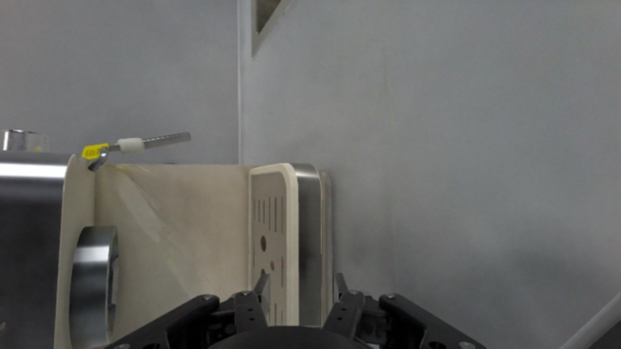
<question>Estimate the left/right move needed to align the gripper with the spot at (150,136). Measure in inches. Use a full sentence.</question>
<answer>Lining my fingers up with the spot at (150,136) takes a sideways move of 9.4 in left.</answer>
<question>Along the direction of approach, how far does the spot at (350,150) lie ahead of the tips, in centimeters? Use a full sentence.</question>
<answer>Along the gripper's pointing direction, the spot at (350,150) lies ahead of the fingertips by 3.0 cm.</answer>
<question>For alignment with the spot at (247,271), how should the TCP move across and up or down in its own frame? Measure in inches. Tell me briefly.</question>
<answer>Move 2.5 in left and 1.0 in down.</answer>
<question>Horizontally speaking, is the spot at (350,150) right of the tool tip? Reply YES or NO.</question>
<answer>YES</answer>
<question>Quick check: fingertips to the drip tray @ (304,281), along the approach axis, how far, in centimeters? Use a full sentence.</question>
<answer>Along the gripper's pointing direction, the drip tray @ (304,281) lies ahead of the fingertips by 2.1 cm.</answer>
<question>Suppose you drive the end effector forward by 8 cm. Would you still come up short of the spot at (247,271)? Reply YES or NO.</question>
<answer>YES</answer>
